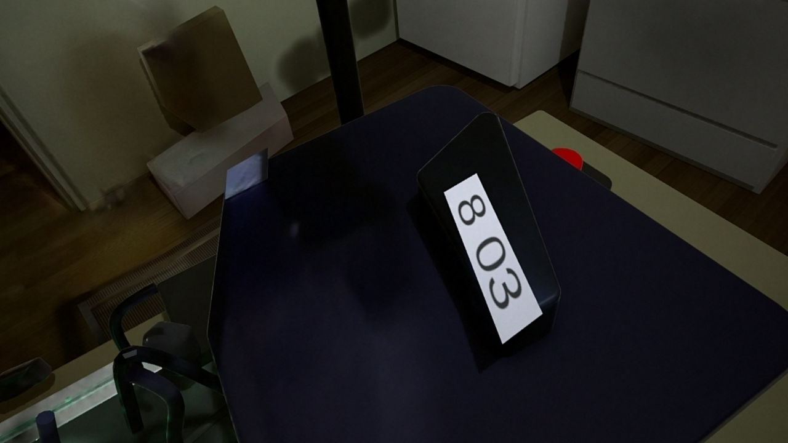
Q: width check, the black wedge-shaped block vs 0.06 m: is it wider
(Y/N)
A: Y
